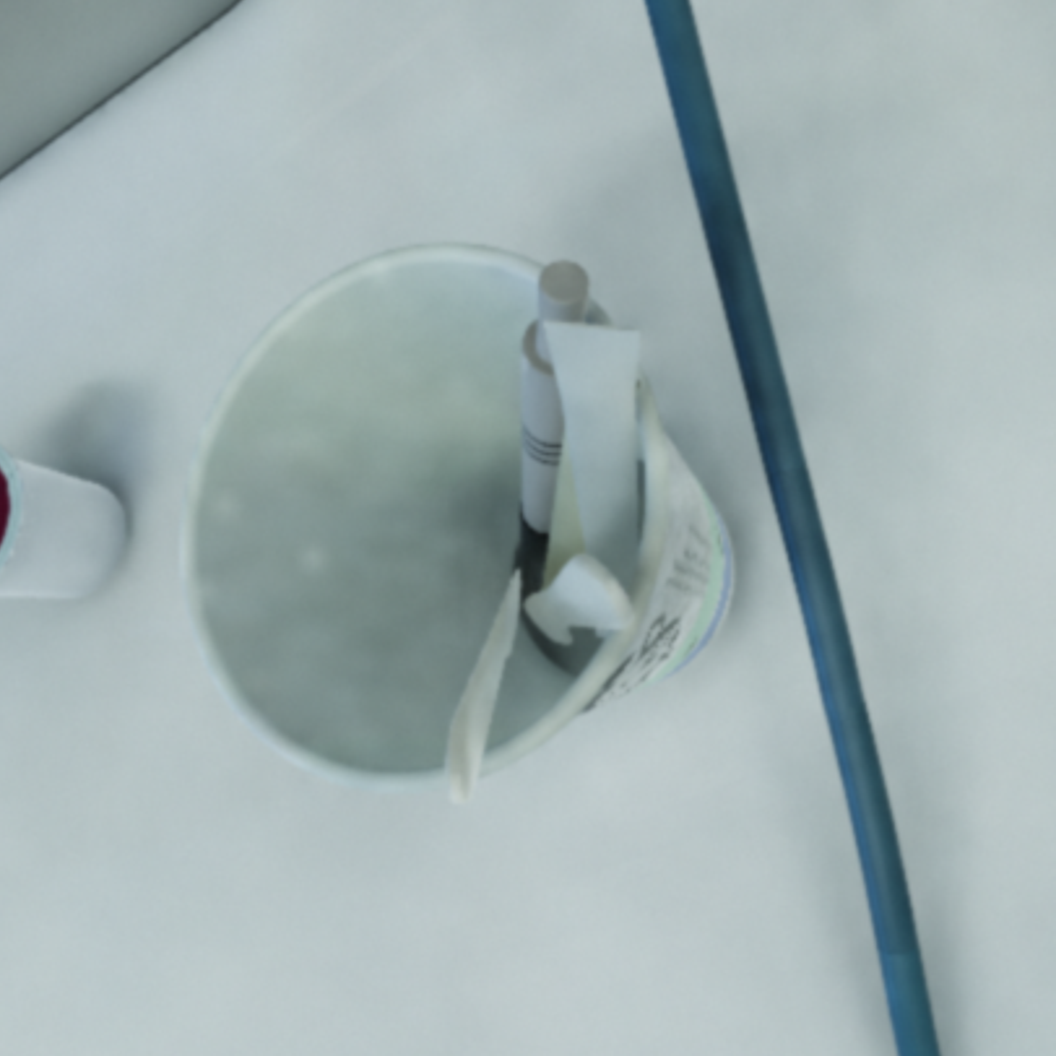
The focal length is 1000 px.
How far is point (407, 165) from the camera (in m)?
0.318
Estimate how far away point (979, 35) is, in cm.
26.0
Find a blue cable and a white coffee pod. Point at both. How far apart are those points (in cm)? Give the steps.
Blue cable: pixel (903, 935), depth ≈ 19.1 cm
White coffee pod: pixel (16, 542), depth ≈ 28.3 cm
Gap across the image ≈ 23.2 cm
Depth gap = 28.3 − 19.1 = 9.2 cm
Total distance = √(gap across the image² + depth gap²) = √(23.2² + 9.2²) = 25.0 cm
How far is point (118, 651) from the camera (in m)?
0.318
